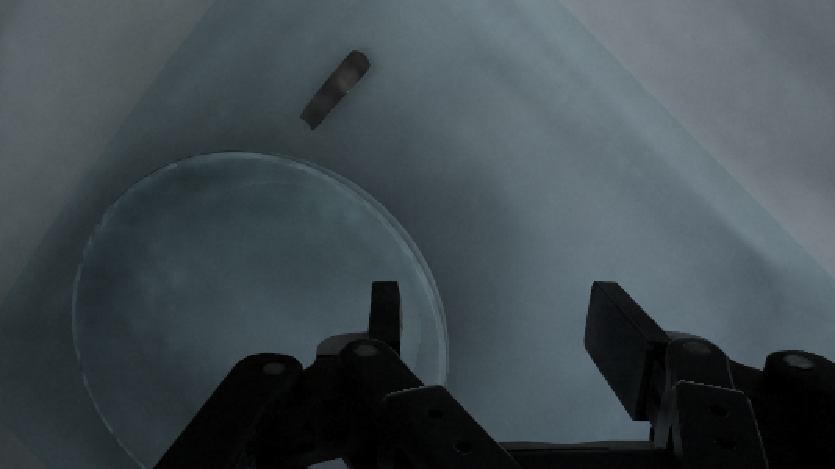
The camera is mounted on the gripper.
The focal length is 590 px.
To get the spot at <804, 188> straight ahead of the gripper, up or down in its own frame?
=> Up
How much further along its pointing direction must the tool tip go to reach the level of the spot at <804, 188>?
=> Approx. 0.8 cm
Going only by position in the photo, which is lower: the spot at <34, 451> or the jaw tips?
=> The spot at <34, 451>
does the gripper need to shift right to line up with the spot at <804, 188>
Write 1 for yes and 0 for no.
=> 1
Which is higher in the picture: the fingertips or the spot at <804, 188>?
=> The spot at <804, 188>
